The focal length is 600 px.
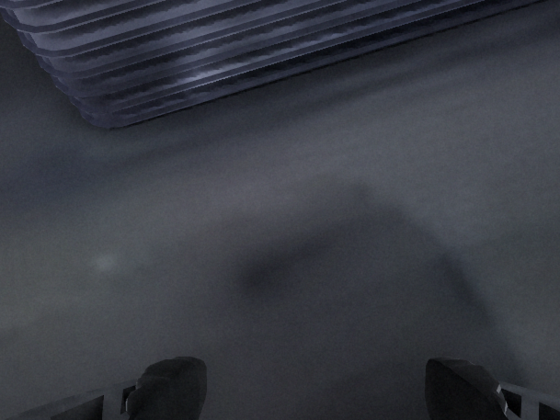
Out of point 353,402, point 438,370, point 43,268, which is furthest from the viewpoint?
point 43,268

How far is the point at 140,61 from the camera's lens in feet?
0.524

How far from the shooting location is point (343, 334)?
0.518 ft

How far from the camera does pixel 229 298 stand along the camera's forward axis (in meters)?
0.165

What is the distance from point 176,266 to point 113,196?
0.029 m

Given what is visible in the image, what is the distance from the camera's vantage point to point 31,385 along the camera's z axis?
0.162 meters

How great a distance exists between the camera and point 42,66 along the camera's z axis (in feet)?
0.531

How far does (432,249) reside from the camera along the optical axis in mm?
164

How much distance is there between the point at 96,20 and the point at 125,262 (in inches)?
2.57

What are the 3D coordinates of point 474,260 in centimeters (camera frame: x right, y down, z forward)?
(5.3, 1.4, 16.1)

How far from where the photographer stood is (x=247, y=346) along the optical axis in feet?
0.524

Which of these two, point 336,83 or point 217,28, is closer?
point 217,28

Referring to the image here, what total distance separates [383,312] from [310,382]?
0.027 meters

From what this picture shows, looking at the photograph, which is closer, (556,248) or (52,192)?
(556,248)

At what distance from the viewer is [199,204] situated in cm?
17.5

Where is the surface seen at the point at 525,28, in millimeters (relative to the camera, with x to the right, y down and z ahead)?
(76, -56, 185)

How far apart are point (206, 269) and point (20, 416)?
0.281ft

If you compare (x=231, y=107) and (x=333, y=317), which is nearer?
(x=333, y=317)

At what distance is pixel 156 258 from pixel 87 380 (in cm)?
3.7

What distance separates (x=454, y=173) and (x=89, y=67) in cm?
10.3

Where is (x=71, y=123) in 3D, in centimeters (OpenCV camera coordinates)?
(-6.4, -2.7, 18.9)

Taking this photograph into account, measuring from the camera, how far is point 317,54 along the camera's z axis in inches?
7.21

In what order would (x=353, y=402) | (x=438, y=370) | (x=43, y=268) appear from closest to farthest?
1. (x=438, y=370)
2. (x=353, y=402)
3. (x=43, y=268)
